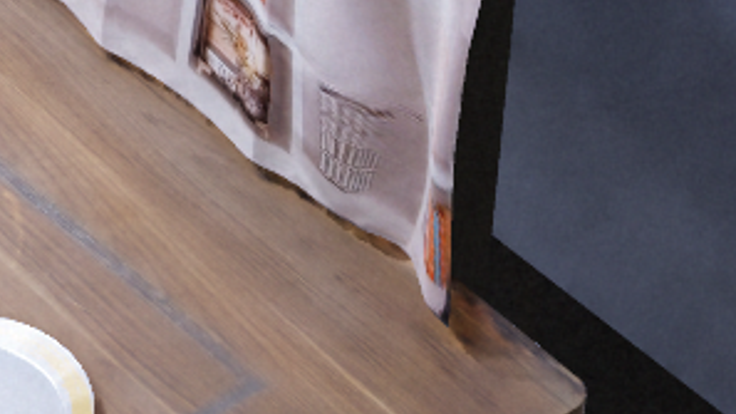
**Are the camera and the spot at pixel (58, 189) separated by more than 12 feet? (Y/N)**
Y

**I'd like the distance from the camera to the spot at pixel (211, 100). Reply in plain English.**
Roughly 16 feet from the viewpoint.

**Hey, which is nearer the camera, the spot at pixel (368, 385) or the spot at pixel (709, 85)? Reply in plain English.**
The spot at pixel (368, 385) is closer.

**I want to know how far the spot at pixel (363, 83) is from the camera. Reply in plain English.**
Looks like 15 feet.

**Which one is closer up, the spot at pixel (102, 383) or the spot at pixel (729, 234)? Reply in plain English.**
That's the spot at pixel (102, 383).

